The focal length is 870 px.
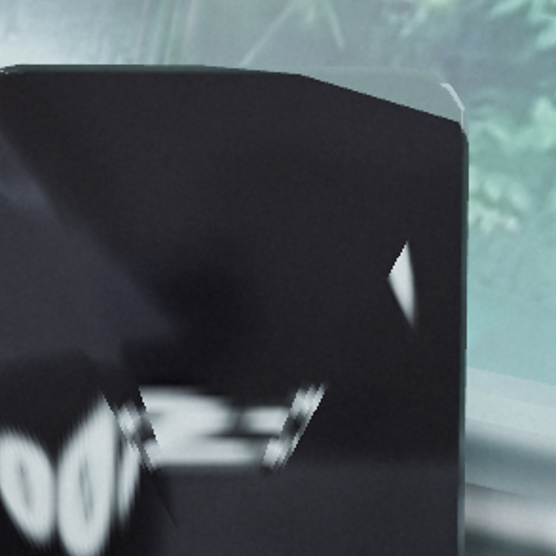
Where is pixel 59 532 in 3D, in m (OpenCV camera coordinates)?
(-0.030, 0.036, 0.118)

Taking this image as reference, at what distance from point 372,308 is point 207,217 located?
26 millimetres

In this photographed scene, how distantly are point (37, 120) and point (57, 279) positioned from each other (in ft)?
0.07

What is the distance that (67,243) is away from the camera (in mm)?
120

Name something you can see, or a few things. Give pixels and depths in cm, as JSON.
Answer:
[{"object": "phone", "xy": [289, 435], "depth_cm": 12.2}]

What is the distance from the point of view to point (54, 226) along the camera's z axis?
4.70 inches

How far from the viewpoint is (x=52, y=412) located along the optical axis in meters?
0.12

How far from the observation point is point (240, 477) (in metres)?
0.12

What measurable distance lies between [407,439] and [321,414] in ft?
0.04

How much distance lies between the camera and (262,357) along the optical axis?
122mm

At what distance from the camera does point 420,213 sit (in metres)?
0.12

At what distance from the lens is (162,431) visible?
0.395 ft

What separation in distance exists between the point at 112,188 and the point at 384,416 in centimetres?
5.0

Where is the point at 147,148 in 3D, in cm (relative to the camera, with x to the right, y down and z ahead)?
(-1.8, -1.8, 12.1)

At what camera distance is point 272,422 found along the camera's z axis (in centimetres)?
12.2
